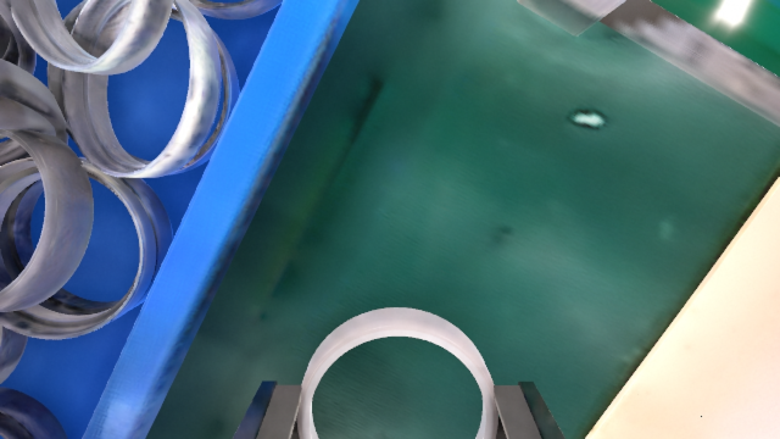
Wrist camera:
Shift needed to aim at the grey ring at pixel <60, 45>, excluding any forward motion? Roughly is fine. Answer in a sentence.
Jog 10 centimetres to the left and 10 centimetres up.
Still short of the grey ring at pixel <60, 45> after the jaws advance 2 centimetres straight ahead?
Yes
